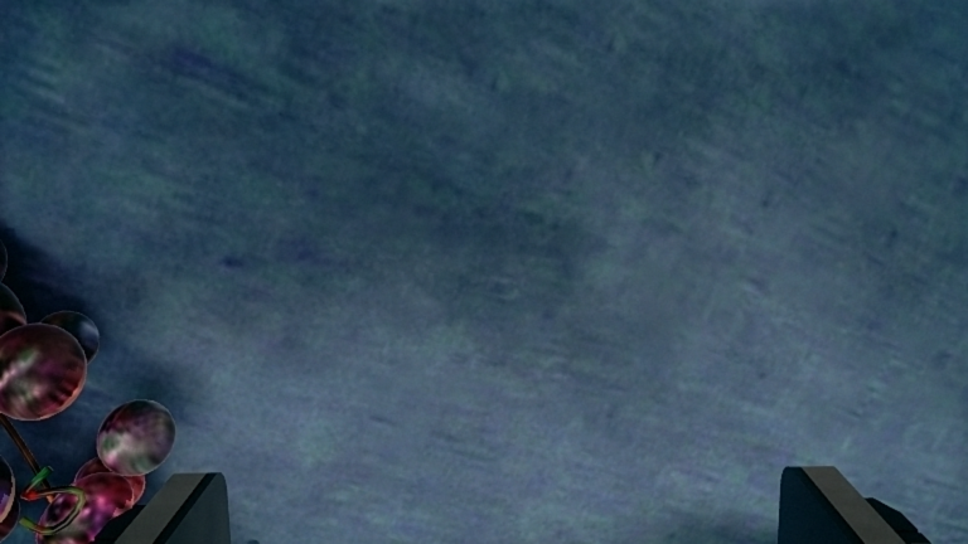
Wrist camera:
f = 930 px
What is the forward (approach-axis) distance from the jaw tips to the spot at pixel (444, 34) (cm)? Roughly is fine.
6 cm in the pointing direction.
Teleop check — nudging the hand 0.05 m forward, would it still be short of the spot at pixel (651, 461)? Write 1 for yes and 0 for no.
1
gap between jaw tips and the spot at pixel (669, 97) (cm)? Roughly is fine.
10 cm.
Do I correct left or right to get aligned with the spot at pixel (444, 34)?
Going by the photo, left.
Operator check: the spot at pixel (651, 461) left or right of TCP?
Looks like right.
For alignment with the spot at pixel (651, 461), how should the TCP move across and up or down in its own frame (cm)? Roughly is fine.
It's 4 cm to the right and 2 cm down in the gripper's frame.
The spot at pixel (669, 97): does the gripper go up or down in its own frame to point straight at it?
In the end effector's frame, the vertical direction toward the spot at pixel (669, 97) is up.
